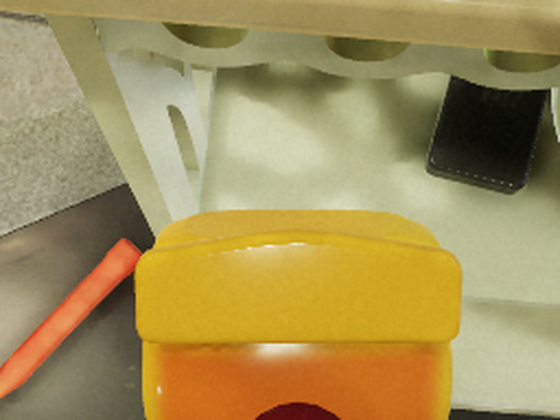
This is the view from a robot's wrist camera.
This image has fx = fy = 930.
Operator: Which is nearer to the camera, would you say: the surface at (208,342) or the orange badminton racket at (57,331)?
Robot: The surface at (208,342).
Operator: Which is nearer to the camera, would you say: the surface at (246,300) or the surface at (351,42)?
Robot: The surface at (246,300).
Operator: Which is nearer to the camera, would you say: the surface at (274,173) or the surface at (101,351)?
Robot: The surface at (274,173).
